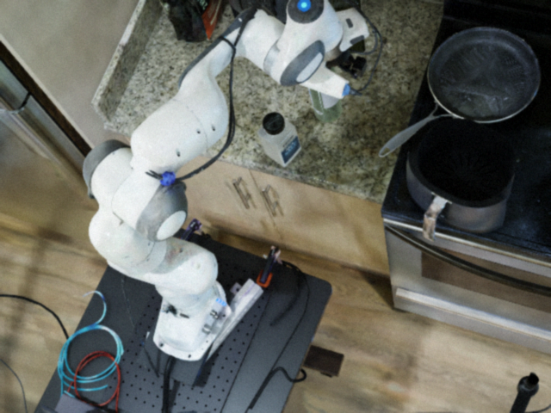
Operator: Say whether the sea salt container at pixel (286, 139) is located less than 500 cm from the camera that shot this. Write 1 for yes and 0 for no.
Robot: 1
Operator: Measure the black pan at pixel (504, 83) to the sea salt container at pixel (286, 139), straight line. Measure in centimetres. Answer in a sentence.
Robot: It's about 57 cm.
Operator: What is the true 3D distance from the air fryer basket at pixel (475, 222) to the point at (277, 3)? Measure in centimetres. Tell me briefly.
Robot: Looks like 73 cm.
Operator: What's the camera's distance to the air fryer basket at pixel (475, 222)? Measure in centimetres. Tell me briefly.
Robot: Roughly 185 cm.
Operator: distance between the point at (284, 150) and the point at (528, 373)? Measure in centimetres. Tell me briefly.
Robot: Close to 127 cm.
